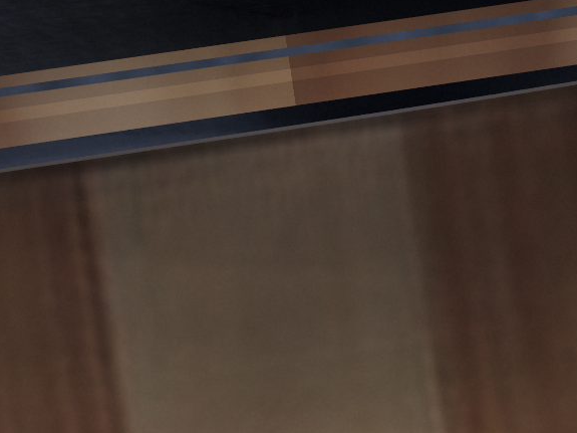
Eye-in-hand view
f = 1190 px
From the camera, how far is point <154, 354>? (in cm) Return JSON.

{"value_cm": 11.7}

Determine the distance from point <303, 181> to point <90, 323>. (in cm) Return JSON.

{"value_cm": 2.5}

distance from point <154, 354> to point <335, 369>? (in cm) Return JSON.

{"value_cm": 1.8}

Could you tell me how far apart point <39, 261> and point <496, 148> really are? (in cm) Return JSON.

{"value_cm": 4.6}

